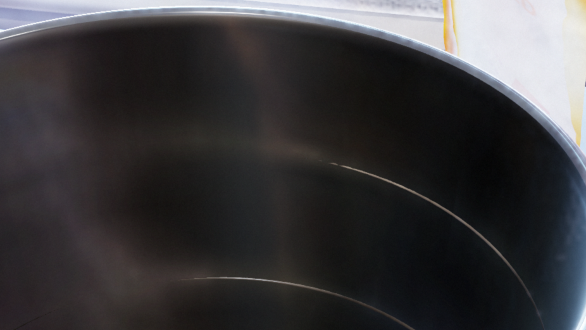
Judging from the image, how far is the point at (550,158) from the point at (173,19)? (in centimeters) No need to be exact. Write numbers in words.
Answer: sixteen centimetres
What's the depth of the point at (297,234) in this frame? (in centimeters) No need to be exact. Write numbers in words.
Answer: sixty-four centimetres
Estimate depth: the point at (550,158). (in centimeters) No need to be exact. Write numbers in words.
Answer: fifty-four centimetres
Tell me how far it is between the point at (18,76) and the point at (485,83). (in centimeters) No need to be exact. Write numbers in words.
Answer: eighteen centimetres
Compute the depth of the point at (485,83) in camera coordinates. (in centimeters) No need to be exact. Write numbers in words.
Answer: fifty-seven centimetres
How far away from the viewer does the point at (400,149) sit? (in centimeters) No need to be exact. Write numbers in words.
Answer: sixty-one centimetres
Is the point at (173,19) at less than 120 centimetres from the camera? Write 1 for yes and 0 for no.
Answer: 1
